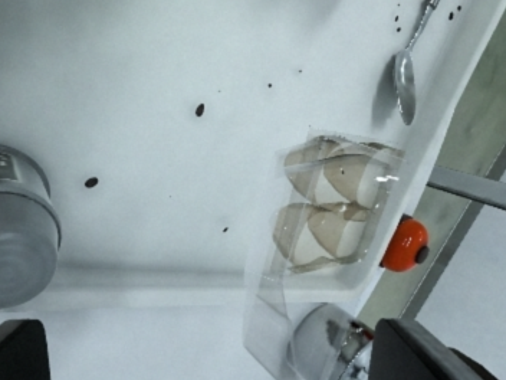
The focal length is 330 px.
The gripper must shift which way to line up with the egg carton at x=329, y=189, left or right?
right

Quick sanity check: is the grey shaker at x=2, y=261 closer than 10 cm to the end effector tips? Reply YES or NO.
YES

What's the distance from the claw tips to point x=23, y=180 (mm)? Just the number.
91

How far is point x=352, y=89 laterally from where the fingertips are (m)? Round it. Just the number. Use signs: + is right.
0.11

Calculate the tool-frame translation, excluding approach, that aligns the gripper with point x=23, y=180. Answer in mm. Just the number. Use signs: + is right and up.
[-69, 31]

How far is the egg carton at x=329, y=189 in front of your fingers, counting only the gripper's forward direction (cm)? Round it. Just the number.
4

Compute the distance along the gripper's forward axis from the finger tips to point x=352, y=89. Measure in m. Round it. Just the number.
0.21

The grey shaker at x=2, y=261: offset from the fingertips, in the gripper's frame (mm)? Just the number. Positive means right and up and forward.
[-60, 12, 19]

